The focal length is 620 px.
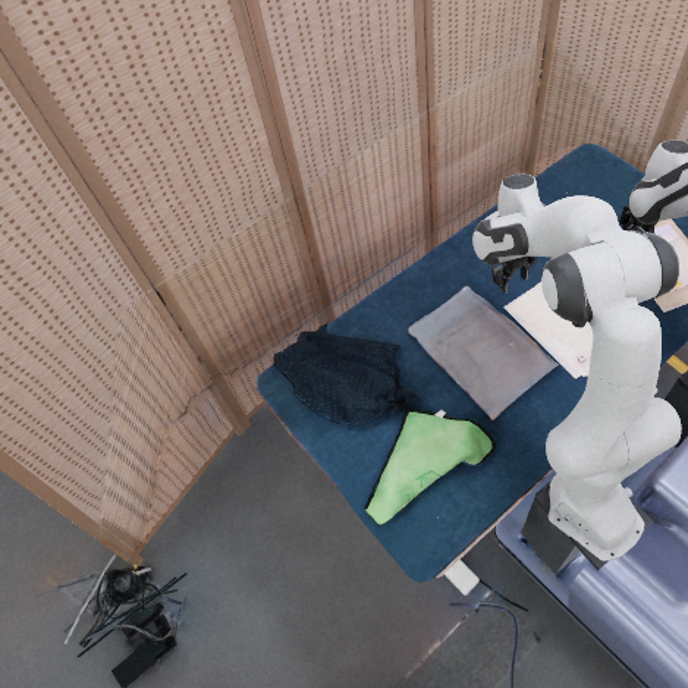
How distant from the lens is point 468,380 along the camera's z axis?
1.582m

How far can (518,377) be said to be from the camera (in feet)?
5.110

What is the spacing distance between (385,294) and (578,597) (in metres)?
0.997

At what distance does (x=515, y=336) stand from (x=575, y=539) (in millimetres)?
542

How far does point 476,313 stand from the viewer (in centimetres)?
167.7

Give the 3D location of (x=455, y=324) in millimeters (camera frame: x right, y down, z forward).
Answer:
(302, -52, 1670)

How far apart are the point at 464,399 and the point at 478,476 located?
0.206 metres

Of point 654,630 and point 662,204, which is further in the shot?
point 654,630

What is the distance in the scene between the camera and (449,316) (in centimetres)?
169.5

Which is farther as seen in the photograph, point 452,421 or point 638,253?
point 452,421

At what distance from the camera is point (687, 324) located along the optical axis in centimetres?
159.1

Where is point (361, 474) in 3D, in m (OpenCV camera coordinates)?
(0.043, 0.313, 1.502)

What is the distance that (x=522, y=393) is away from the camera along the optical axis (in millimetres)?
1553

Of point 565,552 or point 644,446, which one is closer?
point 644,446

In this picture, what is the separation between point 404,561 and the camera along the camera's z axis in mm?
1379

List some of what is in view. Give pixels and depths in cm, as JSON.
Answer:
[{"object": "green cloth", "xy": [401, 481], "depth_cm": 146.3}, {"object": "dark cloth bag", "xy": [342, 392], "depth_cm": 160.1}, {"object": "grey pouch", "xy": [461, 339], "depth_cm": 164.2}]

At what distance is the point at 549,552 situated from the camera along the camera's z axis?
1.578 metres

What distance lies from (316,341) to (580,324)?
871 mm
